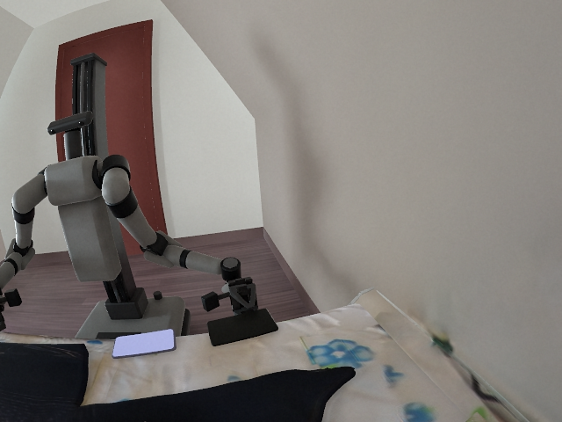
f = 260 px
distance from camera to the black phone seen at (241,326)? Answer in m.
0.518
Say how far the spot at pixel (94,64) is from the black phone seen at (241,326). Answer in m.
0.969
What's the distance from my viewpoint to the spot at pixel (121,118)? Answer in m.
1.742
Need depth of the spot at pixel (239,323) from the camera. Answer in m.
0.528
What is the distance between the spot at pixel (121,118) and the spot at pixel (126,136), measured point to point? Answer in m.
0.170
